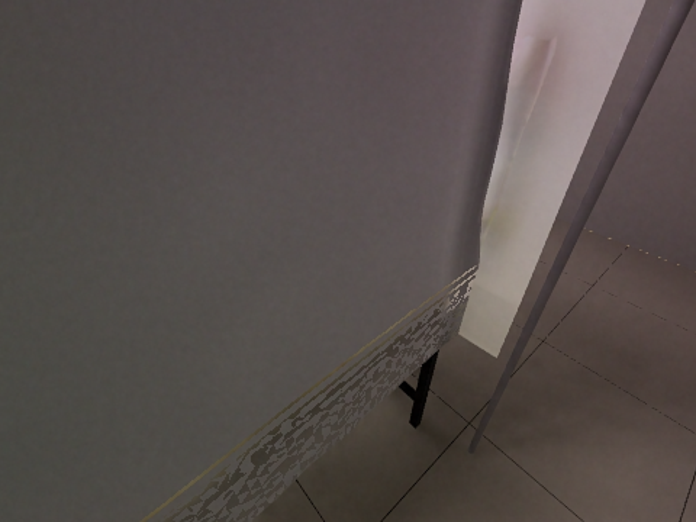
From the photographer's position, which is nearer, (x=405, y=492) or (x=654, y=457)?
(x=405, y=492)

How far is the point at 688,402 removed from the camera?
1.364 meters

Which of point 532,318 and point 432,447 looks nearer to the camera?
point 532,318

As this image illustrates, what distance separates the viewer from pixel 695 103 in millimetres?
1758

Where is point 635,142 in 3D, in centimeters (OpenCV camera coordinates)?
(168.5, -68.3, 200.0)

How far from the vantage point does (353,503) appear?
1.095m

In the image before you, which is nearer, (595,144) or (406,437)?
(406,437)

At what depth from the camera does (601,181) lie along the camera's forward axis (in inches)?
23.37

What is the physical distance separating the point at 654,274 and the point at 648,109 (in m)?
0.930

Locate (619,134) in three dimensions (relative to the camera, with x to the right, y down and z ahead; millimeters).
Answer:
(436, -201, 547)

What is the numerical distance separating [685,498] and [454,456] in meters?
0.722

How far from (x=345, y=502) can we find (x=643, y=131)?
7.928 ft

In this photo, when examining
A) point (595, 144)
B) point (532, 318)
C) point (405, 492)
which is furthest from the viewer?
point (595, 144)

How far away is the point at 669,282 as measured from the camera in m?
1.944

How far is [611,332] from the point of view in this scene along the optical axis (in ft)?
5.411

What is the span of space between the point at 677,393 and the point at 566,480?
692mm

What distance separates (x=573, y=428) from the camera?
50.51 inches

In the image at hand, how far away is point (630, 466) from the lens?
1.179m

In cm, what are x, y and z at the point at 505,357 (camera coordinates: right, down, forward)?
(71.1, 43.2, 153.7)

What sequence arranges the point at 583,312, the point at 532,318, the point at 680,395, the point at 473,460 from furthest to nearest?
the point at 583,312 > the point at 680,395 > the point at 473,460 > the point at 532,318

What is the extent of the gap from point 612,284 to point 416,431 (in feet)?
4.840

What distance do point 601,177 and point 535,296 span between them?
142.8 centimetres

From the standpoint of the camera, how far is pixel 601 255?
214.1 cm
